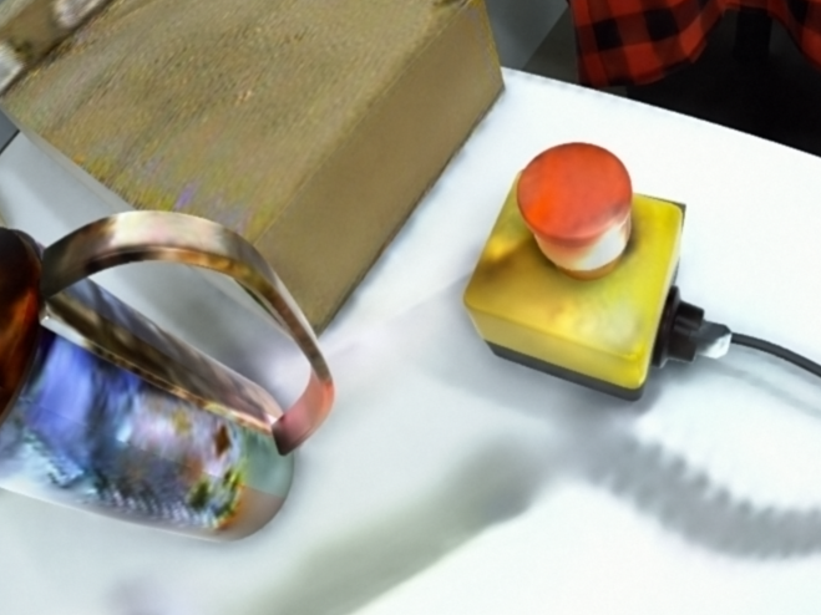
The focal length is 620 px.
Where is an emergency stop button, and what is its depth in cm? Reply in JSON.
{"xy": [568, 239], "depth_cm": 19.2}
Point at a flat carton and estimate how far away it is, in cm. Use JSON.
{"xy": [319, 66], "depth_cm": 31.0}
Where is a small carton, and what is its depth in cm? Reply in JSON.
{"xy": [0, 52], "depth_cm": 39.8}
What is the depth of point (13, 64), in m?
0.411
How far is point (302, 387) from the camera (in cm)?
29.4
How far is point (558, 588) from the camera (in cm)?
21.5
